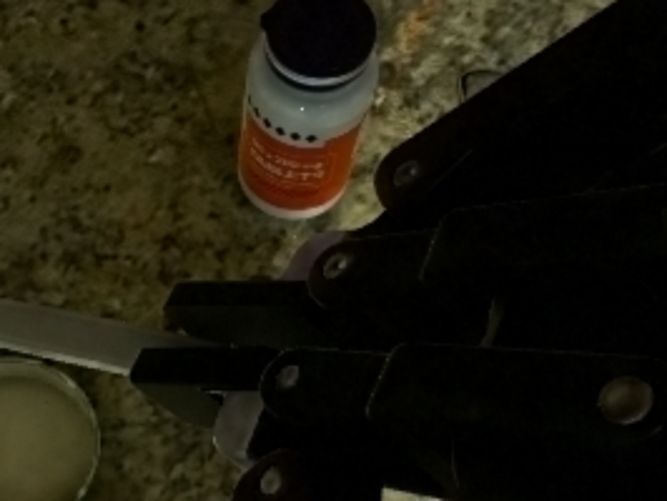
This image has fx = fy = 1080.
> Find the distance between the green container at (13, 467) and the camera.
1. 20.5 cm 2. 42.2 cm
2
> Find the distance between the orange bottle at (297, 184) and the camera.
1. 21.5 cm 2. 10.0 cm 3. 46.1 cm 4. 4.7 cm
3
> Find the distance between the surface at (78, 239) and the camera.
1. 47.4 cm 2. 30.8 cm
1
> Find the distance between the surface at (302, 379) and the camera.
1. 11.2 cm 2. 7.6 cm 3. 24.5 cm 4. 16.6 cm
4
> Find the distance between the surface at (557, 324) and the camera.
1. 14.8 cm 2. 31.2 cm 3. 65.5 cm
1
> Find the distance between the surface at (332, 279) and the camera.
1. 17.6 cm 2. 11.8 cm 3. 7.9 cm
1
> How long would a straight line from the green container at (13, 467) to the surface at (332, 279) be?
1. 15.3 cm 2. 8.1 cm 3. 29.0 cm 4. 55.0 cm
3
